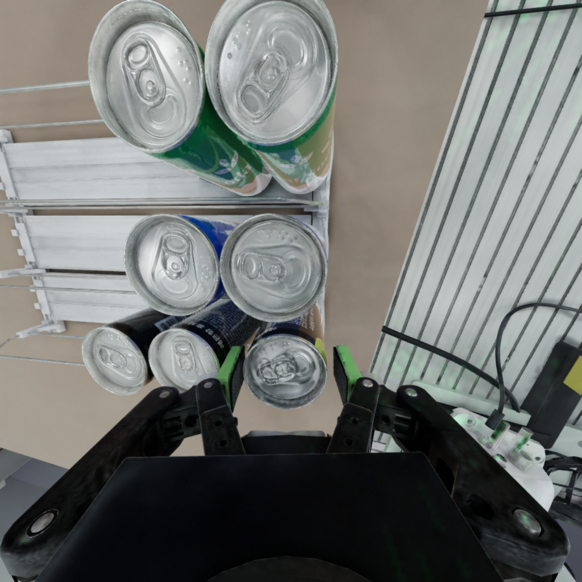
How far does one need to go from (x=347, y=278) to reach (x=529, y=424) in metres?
0.447

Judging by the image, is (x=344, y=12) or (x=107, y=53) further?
(x=344, y=12)

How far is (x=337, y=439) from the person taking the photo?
0.075 metres

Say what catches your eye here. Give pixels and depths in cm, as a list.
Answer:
- blue beverage can (190, 265): 11.5 cm
- black cable (427, 345): 34.1 cm
- green beverage can (280, 70): 8.7 cm
- black beverage can (293, 345): 13.4 cm

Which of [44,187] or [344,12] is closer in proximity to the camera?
[344,12]

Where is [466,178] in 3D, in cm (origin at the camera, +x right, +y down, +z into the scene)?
(25.4, -16.3, 32.1)

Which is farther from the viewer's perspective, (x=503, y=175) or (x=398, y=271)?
(x=503, y=175)

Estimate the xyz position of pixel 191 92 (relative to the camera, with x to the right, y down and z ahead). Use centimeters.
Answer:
(-4.2, -8.4, 9.4)

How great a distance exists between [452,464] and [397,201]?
0.692ft

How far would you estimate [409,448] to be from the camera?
10.0 centimetres

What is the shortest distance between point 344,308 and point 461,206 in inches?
10.01

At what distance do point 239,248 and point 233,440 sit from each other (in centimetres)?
7.9

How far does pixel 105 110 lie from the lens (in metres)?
0.099

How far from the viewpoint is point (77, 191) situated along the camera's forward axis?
252 millimetres

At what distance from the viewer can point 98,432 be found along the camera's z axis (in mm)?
368

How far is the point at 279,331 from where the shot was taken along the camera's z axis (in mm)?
135

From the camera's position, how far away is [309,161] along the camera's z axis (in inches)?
4.90

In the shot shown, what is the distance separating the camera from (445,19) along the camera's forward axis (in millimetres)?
179
